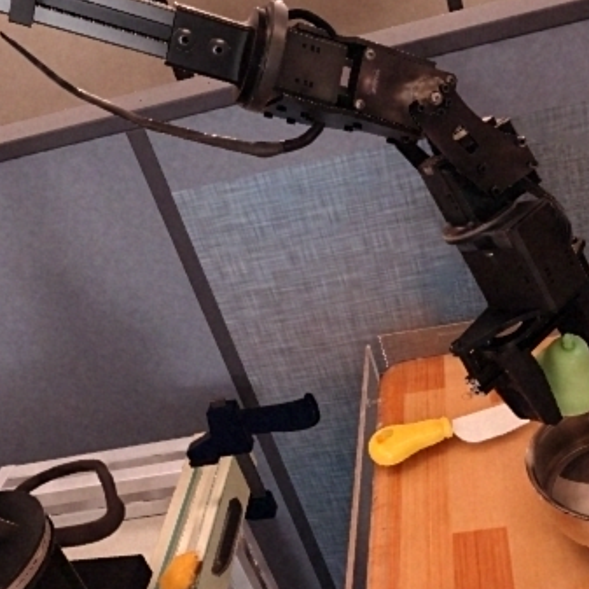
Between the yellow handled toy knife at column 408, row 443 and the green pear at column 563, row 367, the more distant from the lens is the yellow handled toy knife.
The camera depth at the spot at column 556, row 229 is 34 cm.
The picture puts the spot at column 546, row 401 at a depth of 37 cm.
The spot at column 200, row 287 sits 62 cm from the camera.
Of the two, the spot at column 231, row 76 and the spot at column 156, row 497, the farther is the spot at column 156, row 497.
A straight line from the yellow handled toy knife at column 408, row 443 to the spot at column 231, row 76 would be 27 cm long.
